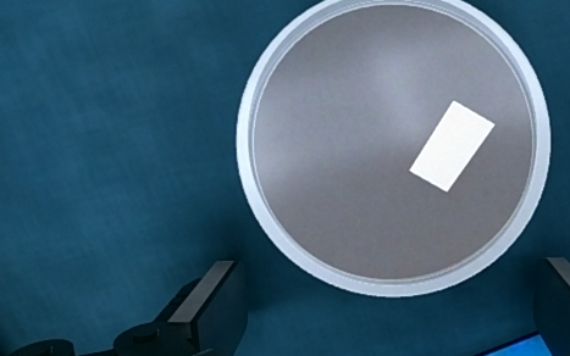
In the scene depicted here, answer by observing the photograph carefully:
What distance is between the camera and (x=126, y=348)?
10.5cm

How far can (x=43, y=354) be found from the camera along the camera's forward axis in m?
0.10

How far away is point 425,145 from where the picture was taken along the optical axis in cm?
12.3

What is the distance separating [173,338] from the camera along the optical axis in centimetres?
10.6

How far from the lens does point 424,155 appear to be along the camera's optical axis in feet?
0.41

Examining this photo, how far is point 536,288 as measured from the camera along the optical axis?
133 mm

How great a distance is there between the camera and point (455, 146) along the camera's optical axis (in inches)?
4.79

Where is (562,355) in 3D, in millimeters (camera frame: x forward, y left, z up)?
(113, -70, -44)

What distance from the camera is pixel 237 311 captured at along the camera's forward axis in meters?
0.14

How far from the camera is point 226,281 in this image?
0.13 metres
